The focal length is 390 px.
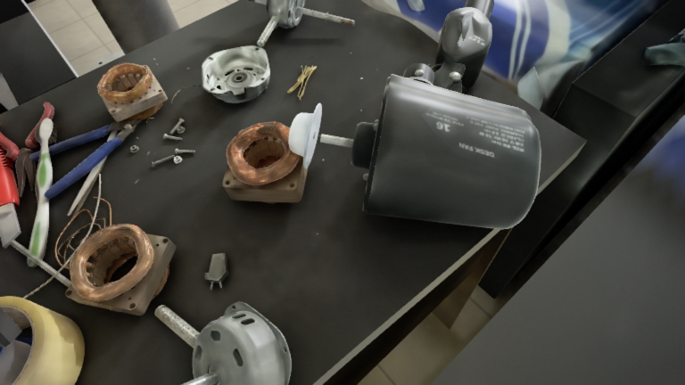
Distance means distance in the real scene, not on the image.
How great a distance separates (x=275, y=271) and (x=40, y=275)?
0.23 meters

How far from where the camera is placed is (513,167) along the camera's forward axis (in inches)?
12.38

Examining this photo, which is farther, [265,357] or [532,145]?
[532,145]

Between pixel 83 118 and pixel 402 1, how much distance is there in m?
0.58

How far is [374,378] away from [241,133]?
779 millimetres

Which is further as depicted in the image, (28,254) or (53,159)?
(53,159)

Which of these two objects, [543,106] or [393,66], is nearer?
[393,66]

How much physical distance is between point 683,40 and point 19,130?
33.44 inches

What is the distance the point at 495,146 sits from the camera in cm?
31.9

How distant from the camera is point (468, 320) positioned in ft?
3.33

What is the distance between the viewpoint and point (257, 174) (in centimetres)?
36.9

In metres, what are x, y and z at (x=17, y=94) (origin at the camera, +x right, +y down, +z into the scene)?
(-1.082, -0.325, 1.298)

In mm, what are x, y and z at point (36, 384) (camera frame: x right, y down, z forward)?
(-227, 142, 288)

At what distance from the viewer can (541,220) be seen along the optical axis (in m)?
0.71

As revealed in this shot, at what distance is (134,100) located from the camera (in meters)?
0.47

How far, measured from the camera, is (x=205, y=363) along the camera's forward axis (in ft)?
0.93

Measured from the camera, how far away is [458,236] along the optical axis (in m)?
0.38
